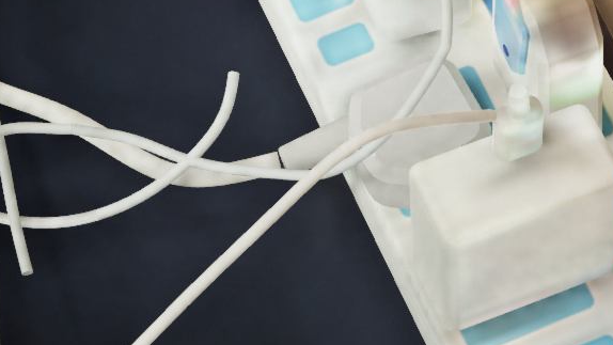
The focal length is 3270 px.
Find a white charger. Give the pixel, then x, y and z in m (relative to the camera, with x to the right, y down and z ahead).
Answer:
[513,220], at (0.048, 0.011, 0.753)

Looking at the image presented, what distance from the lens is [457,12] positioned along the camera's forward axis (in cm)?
82.7

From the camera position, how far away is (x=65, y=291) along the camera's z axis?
2.756 ft

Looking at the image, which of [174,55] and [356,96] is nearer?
[356,96]

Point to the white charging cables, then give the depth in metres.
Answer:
(175, 157), 0.807 metres

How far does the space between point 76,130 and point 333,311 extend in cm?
8.4

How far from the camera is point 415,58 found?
0.831 m

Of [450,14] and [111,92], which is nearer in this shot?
[450,14]

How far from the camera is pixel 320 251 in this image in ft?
2.765

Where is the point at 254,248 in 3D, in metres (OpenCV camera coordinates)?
(-0.013, 0.020, 0.844)

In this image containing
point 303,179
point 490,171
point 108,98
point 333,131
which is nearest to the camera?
point 303,179

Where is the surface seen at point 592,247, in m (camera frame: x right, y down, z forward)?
(0.068, 0.018, 0.783)

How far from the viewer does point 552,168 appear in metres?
0.757

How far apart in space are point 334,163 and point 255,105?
0.560 ft

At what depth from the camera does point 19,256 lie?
2.637ft

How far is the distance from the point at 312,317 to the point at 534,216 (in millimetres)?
99

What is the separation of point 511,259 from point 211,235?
0.105 m

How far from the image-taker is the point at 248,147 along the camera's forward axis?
2.811ft

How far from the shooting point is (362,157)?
30.90 inches
